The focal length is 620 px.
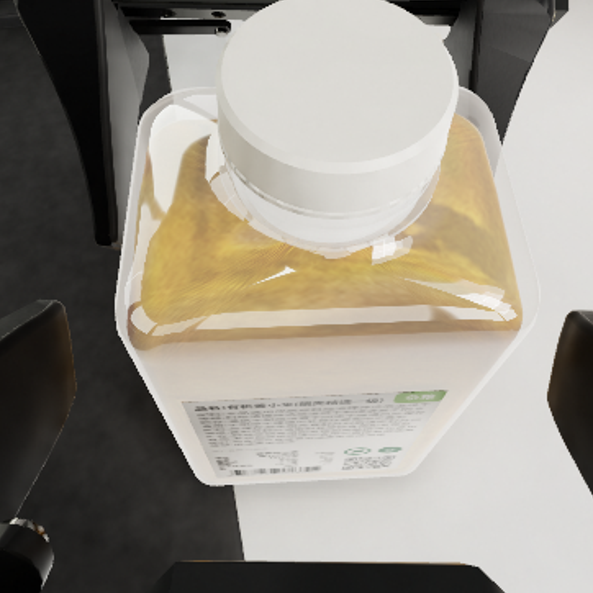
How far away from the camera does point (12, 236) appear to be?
0.259m

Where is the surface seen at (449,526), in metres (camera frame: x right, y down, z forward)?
(0.051, 0.075, 0.210)

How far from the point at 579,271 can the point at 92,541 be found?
0.685 feet

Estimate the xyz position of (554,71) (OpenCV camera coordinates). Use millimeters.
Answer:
(133, -116, 308)

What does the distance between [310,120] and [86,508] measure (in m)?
0.172

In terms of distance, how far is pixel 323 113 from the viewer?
0.087 meters

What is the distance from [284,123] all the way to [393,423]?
0.090 m

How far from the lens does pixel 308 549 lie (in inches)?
8.12

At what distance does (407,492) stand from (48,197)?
19.1cm

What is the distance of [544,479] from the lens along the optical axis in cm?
21.6

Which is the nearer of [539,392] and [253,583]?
[253,583]

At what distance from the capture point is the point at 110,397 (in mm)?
228

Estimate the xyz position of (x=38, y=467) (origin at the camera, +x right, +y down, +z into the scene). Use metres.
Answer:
(-0.047, 0.031, 0.116)

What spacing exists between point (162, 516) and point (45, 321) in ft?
0.385

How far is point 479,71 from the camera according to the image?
0.537ft

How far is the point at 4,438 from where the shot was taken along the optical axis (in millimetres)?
102

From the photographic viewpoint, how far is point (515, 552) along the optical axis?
0.206 m

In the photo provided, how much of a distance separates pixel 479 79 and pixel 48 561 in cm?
15.6

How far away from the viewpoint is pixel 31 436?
11.1 centimetres
